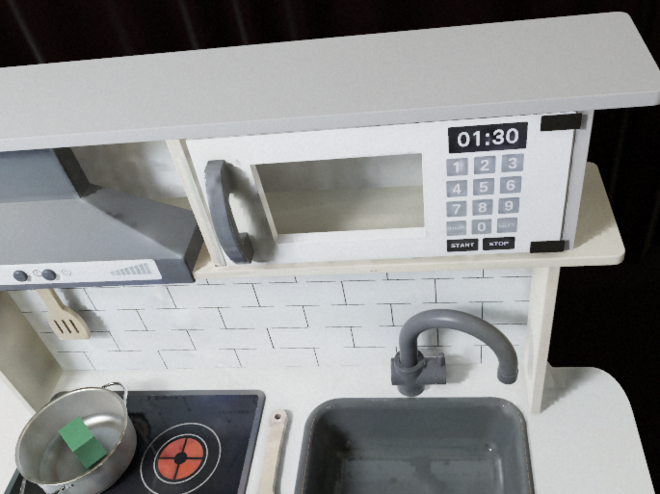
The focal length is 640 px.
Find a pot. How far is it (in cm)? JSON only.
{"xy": [42, 439], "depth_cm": 72.2}
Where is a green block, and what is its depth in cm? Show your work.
Location: (92, 452)
Edges: (68, 423), (96, 461)
Apparent span = √((96 - 68)² + (461 - 423)²) = 47 px
True span ≈ 5.2 cm
Distance from the camera = focal length × true span / apparent span = 640 × 5.2 / 47 = 70.8 cm
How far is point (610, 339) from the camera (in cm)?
142.6
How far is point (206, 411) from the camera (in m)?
0.75
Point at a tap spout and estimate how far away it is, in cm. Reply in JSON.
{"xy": [470, 327], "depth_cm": 61.9}
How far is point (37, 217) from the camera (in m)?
0.54
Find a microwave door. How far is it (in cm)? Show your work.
Location: (393, 212)
Edges: (208, 206), (567, 181)
Apparent span = √((567 - 208)² + (206 - 181)²) = 360 px
True span ≈ 25.5 cm
Distance from the camera = focal length × true span / apparent span = 640 × 25.5 / 360 = 45.3 cm
